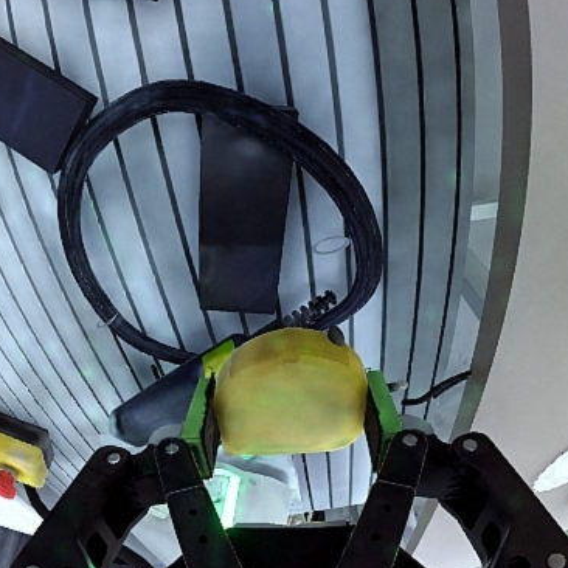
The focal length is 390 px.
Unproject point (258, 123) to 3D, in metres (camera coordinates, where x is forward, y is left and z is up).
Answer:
(0.206, 0.014, 0.090)

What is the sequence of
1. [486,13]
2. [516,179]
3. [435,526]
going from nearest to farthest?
1. [516,179]
2. [435,526]
3. [486,13]

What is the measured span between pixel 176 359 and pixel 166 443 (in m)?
0.220

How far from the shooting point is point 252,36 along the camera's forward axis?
20.1 cm

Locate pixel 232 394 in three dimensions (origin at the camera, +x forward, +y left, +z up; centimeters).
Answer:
(13.6, 1.8, -4.0)

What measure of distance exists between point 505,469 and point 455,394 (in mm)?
1728

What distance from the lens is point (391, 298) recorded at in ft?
1.051

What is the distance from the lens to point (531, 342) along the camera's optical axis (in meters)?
0.146

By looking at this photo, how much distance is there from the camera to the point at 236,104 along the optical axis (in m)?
0.201

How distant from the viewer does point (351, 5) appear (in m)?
0.192

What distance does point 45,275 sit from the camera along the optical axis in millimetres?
286

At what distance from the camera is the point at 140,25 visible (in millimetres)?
189

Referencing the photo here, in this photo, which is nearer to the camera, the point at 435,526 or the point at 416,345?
the point at 435,526

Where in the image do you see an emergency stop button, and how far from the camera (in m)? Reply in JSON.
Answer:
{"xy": [2, 438], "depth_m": 0.367}

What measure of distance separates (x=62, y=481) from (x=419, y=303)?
23.12 inches

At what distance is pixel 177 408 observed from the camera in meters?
0.293

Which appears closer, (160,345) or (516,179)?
(516,179)

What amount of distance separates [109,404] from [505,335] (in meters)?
0.384
